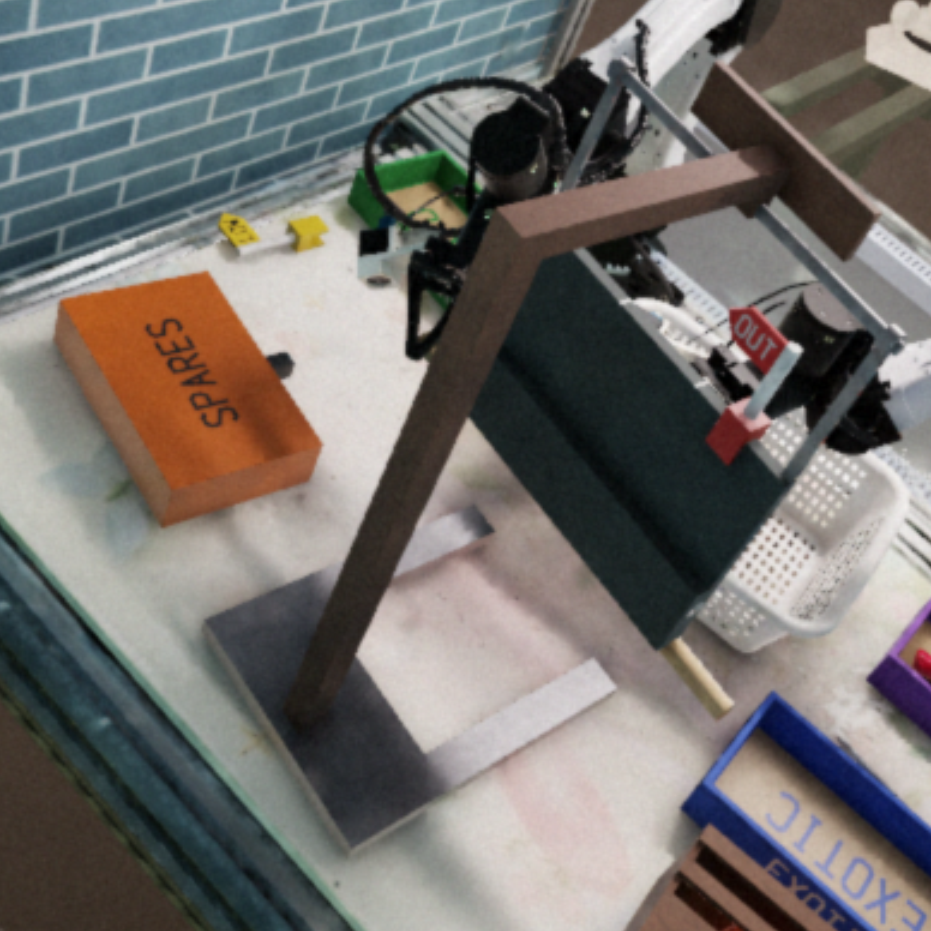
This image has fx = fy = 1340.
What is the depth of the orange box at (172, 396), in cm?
114.6
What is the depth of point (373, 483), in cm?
122.2
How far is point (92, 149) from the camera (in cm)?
124.6
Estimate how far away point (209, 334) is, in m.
1.20
